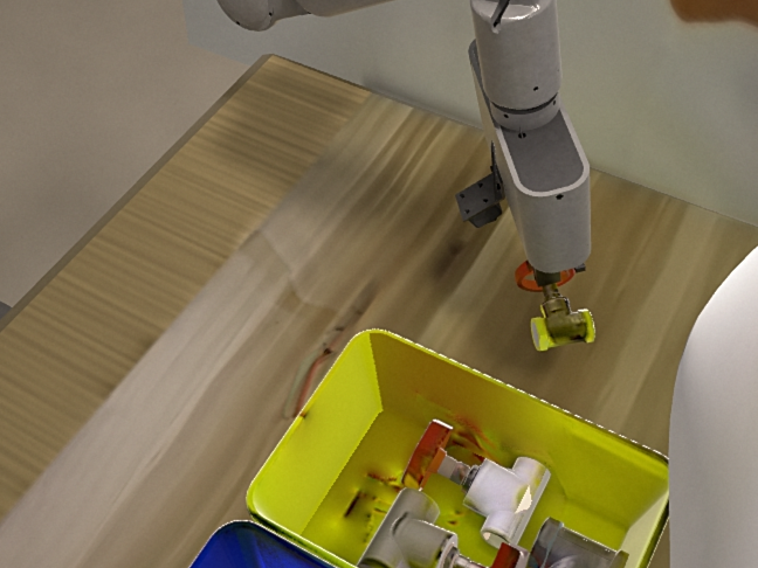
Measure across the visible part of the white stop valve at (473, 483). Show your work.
Physical span ≈ 9.5 cm
Edge pixels: (412, 452), (531, 512)
Apparent span = √((531 − 412)² + (512 − 452)²) = 133 px
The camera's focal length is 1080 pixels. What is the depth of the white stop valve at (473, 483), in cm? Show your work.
Distance = focal length × physical span ÷ apparent span = 1080 × 9.5 ÷ 133 = 77.1 cm
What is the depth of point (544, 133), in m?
0.715
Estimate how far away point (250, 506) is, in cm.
73.3
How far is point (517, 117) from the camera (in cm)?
71.3
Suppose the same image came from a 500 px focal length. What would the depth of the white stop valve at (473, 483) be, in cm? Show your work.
Distance = focal length × physical span ÷ apparent span = 500 × 9.5 ÷ 133 = 35.7 cm
